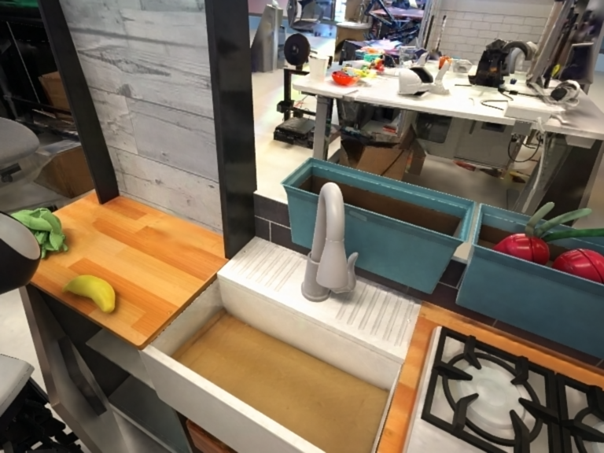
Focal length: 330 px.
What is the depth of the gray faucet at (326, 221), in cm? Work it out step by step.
True size ≈ 12.0 cm
Opposite edges: (324, 184), (331, 288)
Apparent size = √((331 − 324)² + (288 − 184)²) = 104 px
Distance = focal length × true size ÷ apparent size = 330 × 12.0 ÷ 104 = 38.1 cm
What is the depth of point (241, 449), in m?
0.481
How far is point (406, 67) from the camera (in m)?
1.619
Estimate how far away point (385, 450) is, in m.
0.366
